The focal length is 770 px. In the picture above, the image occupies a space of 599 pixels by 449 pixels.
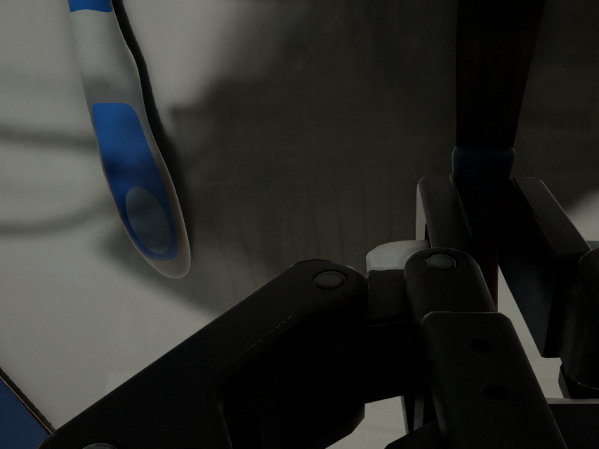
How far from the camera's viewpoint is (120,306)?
0.891 ft

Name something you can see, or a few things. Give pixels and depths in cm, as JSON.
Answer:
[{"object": "blue white utensil", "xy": [134, 139], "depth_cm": 17.7}]

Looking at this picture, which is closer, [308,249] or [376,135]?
[376,135]

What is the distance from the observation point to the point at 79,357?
30.6 centimetres

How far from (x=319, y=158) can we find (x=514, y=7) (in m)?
0.074

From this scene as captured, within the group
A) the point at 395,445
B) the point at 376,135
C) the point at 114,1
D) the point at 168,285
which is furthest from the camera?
the point at 168,285

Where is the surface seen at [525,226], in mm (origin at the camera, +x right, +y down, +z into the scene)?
(45, 0, 151)

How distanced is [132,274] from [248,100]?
0.092 meters

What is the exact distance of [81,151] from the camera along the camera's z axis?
0.668 ft

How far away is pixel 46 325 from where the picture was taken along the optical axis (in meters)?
0.284

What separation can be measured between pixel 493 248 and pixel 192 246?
0.339 feet

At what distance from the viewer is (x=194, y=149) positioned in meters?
0.202

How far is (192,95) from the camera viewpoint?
186 millimetres

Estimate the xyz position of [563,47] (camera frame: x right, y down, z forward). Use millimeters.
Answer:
(59, -40, 170)

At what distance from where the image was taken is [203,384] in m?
0.094

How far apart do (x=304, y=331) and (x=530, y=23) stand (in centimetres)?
7.7

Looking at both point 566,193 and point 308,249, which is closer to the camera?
point 566,193

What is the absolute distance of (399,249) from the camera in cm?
13.8
